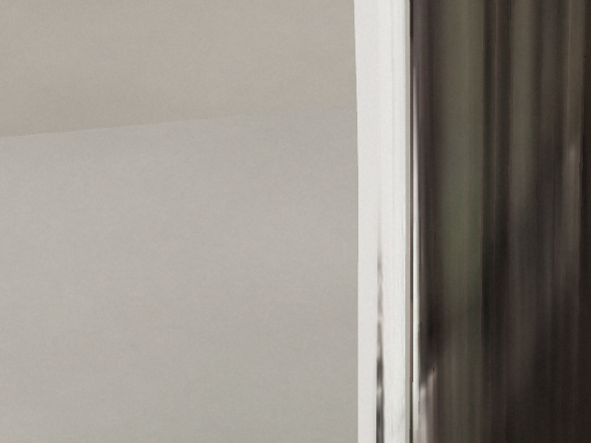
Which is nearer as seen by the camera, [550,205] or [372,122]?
[372,122]

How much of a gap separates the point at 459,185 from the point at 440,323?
0.109 meters

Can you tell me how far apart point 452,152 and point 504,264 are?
123 mm

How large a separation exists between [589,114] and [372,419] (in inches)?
10.14

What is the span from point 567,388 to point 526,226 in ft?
0.548

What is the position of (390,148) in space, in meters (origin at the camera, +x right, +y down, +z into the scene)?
(0.061, -0.047, 1.704)

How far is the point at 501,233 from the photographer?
71.71 inches

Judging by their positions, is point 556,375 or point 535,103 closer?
point 535,103

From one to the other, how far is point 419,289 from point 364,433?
0.111 m

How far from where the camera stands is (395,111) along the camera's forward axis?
1696 mm

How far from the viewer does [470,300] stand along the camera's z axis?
183.3cm

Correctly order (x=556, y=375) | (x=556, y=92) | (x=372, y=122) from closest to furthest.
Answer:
1. (x=372, y=122)
2. (x=556, y=92)
3. (x=556, y=375)

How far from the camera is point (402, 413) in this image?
1.846 m

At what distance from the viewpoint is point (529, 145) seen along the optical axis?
1.799 m

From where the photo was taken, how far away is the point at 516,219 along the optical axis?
1.827 m

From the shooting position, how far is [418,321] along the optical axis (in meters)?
1.803

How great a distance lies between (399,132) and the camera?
5.615ft

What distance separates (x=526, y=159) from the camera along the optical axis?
180.4cm

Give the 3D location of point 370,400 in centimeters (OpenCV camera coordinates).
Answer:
(5.1, 12.2, 180.4)

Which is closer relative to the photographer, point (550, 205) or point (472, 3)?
point (472, 3)

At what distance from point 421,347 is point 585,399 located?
7.85 inches

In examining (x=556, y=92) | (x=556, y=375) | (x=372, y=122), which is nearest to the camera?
(x=372, y=122)

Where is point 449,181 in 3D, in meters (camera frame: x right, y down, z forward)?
(0.102, -0.027, 1.761)
